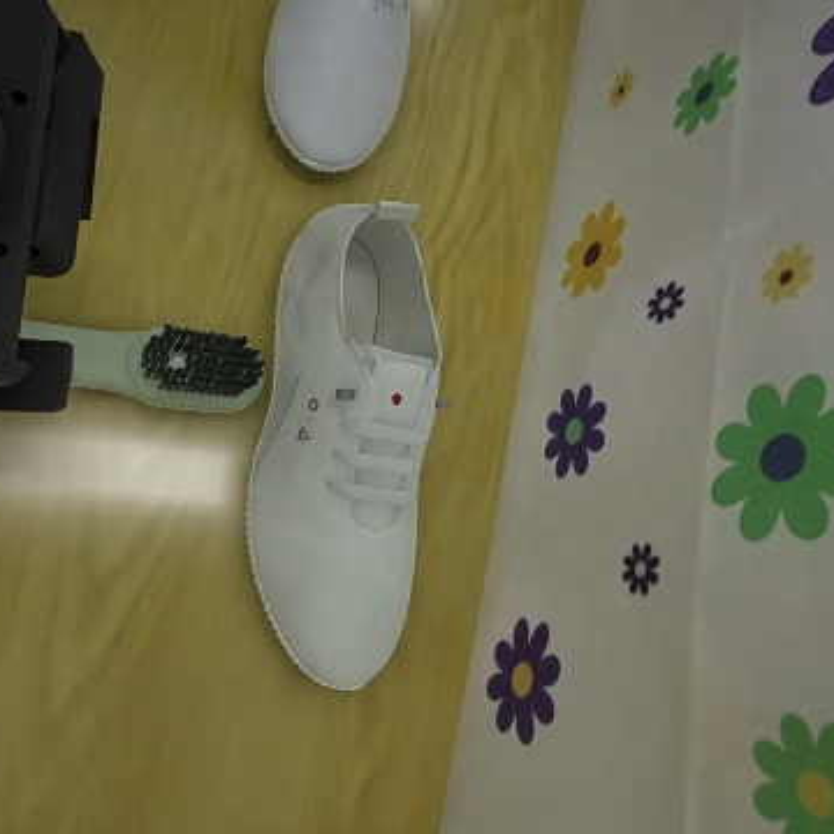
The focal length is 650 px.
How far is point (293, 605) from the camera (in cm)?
32.9
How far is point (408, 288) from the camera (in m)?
0.369
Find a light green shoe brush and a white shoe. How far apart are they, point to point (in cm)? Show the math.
Light green shoe brush: at (228, 385), depth ≈ 31.8 cm
White shoe: at (357, 478), depth ≈ 32.6 cm
Difference in the image plane ≈ 7.8 cm
Depth difference = 32.6 - 31.8 = 0.8 cm
Straight-line distance = √(difference in the image plane² + depth difference²) = √(7.8² + 0.8²) = 7.8 cm
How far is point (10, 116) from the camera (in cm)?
16.0
